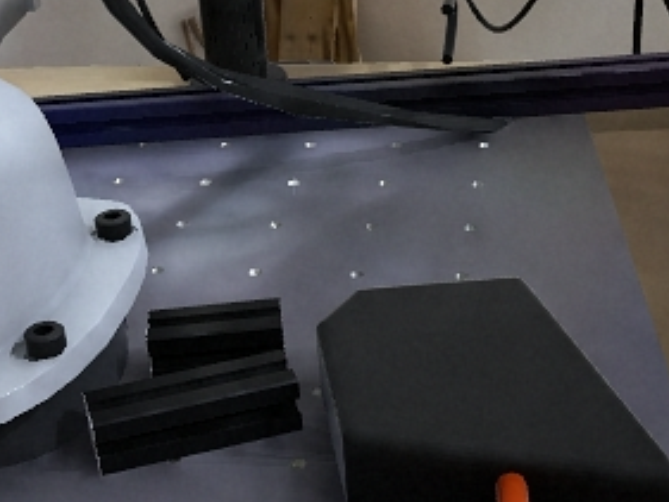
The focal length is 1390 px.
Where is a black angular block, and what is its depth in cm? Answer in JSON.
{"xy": [394, 405], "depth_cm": 40.1}
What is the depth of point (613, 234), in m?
0.54
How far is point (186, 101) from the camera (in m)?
0.65
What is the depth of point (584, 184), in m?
0.58
